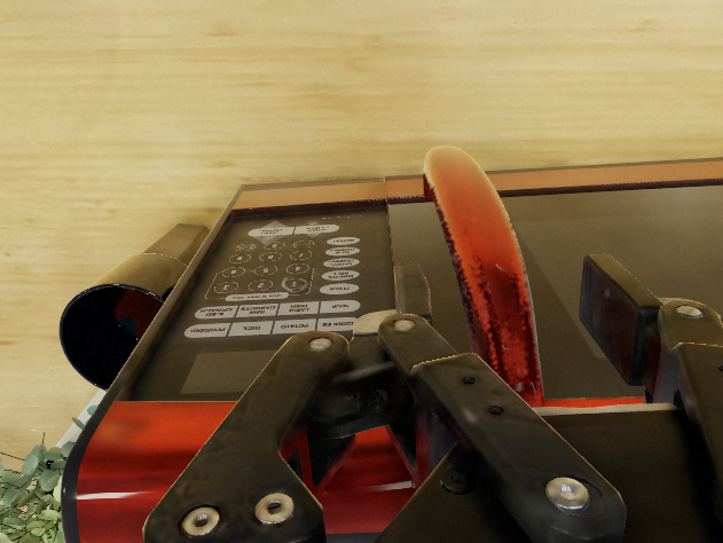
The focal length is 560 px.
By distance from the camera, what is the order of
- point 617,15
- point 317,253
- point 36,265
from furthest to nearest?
1. point 36,265
2. point 617,15
3. point 317,253

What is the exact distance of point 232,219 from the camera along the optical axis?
0.335 meters

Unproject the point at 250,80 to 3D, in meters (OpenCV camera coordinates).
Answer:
(-0.076, -0.131, 0.383)

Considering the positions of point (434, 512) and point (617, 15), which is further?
point (617, 15)

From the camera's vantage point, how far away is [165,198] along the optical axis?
419 mm

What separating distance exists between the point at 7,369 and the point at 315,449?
0.475 meters

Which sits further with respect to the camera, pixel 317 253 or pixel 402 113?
pixel 402 113

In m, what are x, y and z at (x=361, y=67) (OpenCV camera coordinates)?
(0.000, -0.139, 0.378)

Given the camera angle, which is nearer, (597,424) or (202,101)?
(597,424)

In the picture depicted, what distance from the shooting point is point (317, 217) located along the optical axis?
0.332 meters

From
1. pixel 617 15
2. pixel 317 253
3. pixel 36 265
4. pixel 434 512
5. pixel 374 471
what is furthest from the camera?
pixel 36 265

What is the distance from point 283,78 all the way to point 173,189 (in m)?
0.117

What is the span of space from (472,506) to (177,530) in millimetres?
40

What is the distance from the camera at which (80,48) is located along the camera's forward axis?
0.375 metres

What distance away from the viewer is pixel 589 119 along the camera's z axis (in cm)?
39.1

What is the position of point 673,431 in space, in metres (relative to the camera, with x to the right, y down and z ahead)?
(0.050, 0.026, 0.089)

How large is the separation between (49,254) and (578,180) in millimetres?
395

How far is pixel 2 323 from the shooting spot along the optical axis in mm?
467

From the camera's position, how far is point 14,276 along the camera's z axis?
448 millimetres

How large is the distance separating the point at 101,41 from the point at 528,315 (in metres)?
0.349

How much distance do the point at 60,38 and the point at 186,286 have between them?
0.238 m

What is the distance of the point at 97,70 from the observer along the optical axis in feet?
1.250

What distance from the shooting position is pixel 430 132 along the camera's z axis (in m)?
0.396
